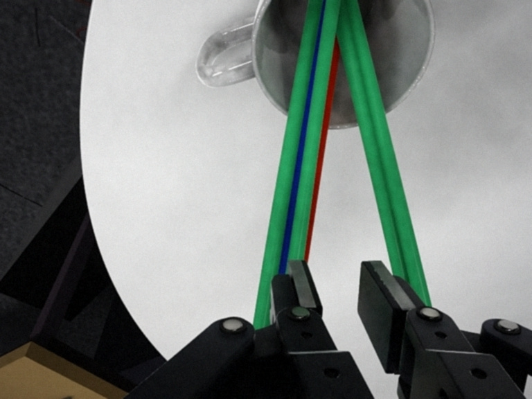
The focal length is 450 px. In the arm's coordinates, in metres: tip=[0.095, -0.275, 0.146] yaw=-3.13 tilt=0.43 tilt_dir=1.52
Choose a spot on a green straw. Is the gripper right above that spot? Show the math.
Green straw: pixel (330, 10)
Where the gripper would land: (312, 161)
Error right in the picture ≈ 0.008 m
Error up in the picture ≈ 0.055 m
Picture right, in the arm's axes = (cos(yaw), sin(yaw)) = (cos(-3.13), sin(-3.13)) = (-1.000, -0.012)
Picture up, in the arm's axes = (-sin(yaw), cos(yaw)) = (0.012, -1.000)
Move = error right × picture right + error up × picture up = 0.008 × (-1.000, -0.012) + 0.055 × (0.012, -1.000) = (-0.007, -0.055) m
New position = tip + move = (0.095, -0.275) + (-0.007, -0.055) = (0.088, -0.330) m
Length of the move = √((-0.007)² + (-0.055)²) = 0.055 m
Lined up (within 0.02 m)? 0.055 ≥ 0.02, so no
